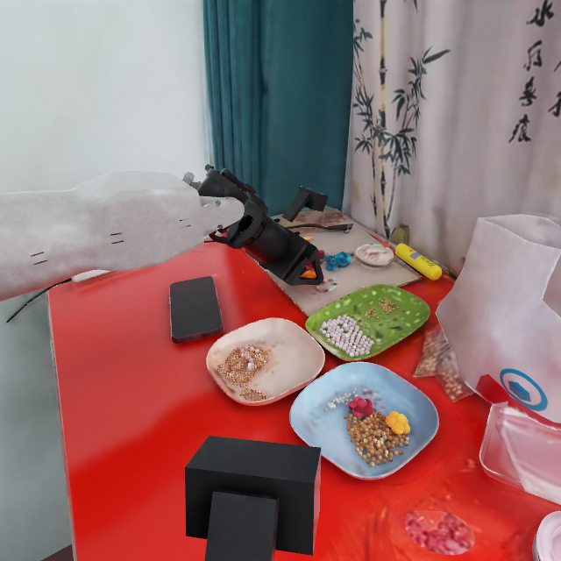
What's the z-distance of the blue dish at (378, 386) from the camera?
49 cm
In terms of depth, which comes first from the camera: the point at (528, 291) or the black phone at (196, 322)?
The point at (528, 291)
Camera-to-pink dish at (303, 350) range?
55 cm
